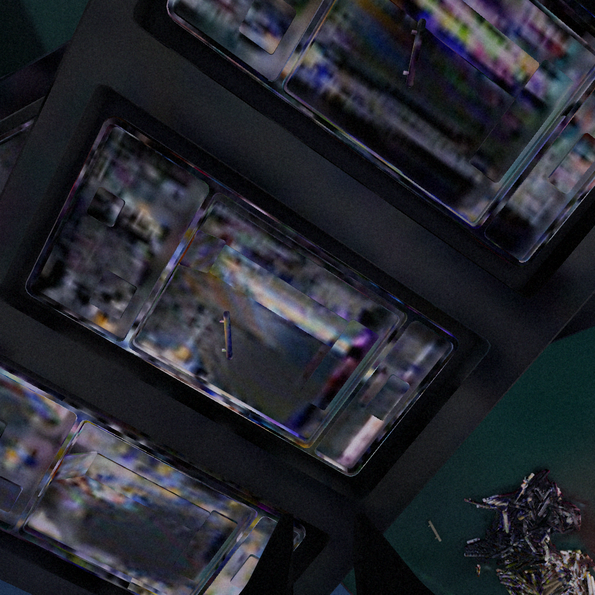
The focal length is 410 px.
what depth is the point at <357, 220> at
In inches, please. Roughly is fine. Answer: 6 in
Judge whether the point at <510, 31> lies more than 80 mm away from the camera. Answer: Yes
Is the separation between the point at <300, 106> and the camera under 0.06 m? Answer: No
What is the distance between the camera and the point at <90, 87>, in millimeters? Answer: 131 mm
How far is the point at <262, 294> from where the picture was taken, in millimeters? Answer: 154 mm
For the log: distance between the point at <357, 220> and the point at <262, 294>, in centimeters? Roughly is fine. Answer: 4 cm
